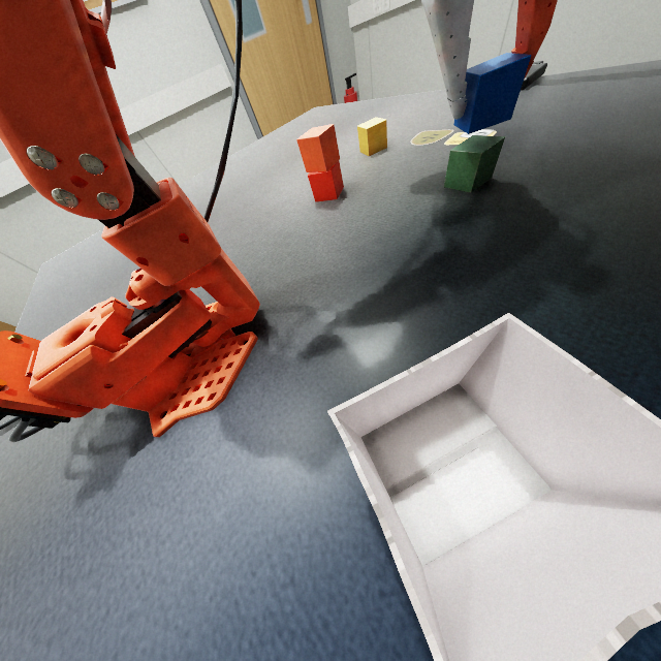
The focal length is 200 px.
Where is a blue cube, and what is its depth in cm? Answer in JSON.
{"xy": [495, 81], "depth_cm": 13.5}
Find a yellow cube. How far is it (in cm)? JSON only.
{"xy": [377, 135], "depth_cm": 27.6}
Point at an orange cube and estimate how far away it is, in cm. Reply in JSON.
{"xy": [324, 151], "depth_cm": 20.9}
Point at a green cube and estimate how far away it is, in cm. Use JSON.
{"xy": [470, 155], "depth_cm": 16.8}
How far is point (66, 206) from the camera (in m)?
0.065
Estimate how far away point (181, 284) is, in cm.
11.8
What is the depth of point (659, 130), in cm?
16.7
